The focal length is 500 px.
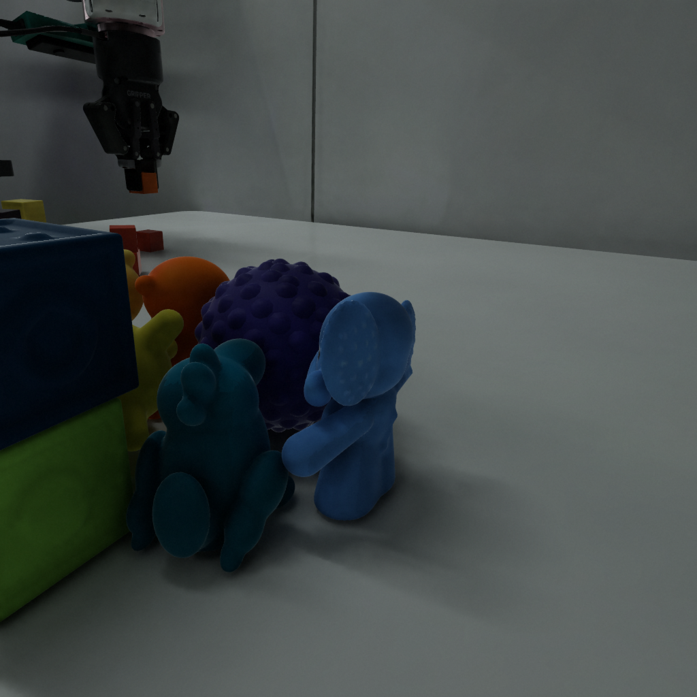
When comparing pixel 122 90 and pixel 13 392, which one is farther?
pixel 122 90

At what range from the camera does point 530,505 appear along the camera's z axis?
210mm

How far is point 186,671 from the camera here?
0.451ft

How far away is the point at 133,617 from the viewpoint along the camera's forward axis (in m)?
0.152

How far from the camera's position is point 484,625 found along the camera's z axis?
0.155 meters

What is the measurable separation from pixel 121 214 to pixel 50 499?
1.263 metres

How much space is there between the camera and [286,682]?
136 millimetres

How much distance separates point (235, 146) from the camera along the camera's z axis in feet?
3.513

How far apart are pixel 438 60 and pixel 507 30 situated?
116mm

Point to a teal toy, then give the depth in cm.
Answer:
(197,509), 15.9 cm

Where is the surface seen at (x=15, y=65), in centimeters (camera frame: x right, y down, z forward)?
(-82.3, -70.1, 124.5)

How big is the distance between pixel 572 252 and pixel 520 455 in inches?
26.69

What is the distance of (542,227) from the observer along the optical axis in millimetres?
880

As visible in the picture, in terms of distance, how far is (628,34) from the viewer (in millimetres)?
750

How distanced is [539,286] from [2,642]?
0.568 meters

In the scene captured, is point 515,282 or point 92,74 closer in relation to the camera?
point 515,282

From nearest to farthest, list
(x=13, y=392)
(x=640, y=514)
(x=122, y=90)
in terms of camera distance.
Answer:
(x=13, y=392)
(x=640, y=514)
(x=122, y=90)

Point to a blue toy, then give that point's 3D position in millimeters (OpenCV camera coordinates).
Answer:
(359, 334), at (3, -4, 161)

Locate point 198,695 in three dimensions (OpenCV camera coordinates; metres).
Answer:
(-0.039, 0.091, 0.131)
